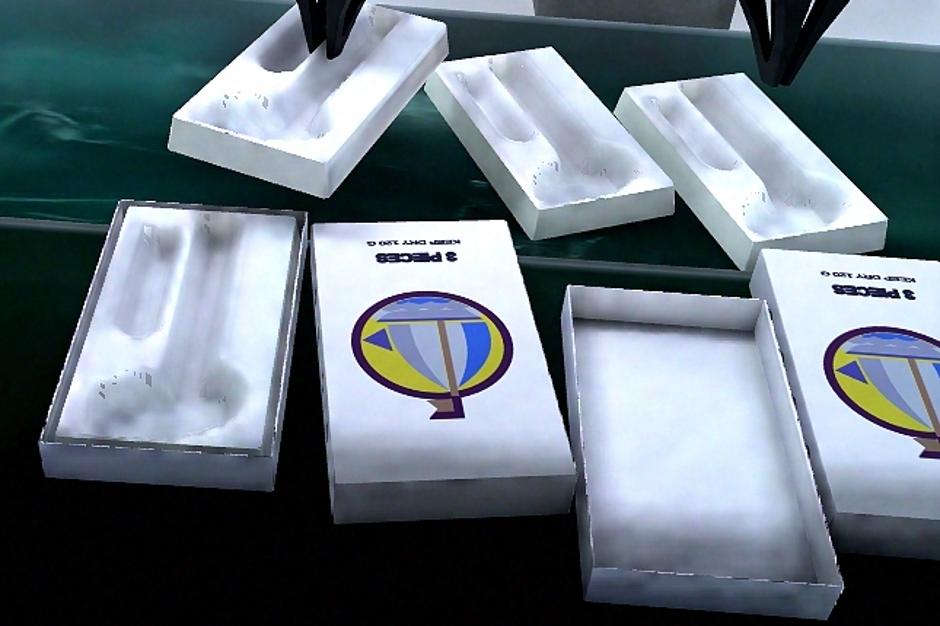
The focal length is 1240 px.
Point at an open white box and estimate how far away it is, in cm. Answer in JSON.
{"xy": [650, 502], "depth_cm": 58.1}
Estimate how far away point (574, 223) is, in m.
0.757
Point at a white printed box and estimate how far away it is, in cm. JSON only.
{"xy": [420, 357], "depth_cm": 61.0}
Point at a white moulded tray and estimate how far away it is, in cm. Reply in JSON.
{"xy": [274, 82], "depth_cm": 71.5}
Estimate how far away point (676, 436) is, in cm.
61.4
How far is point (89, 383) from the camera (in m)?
0.591
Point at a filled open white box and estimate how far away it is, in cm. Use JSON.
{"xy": [64, 457], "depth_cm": 56.6}
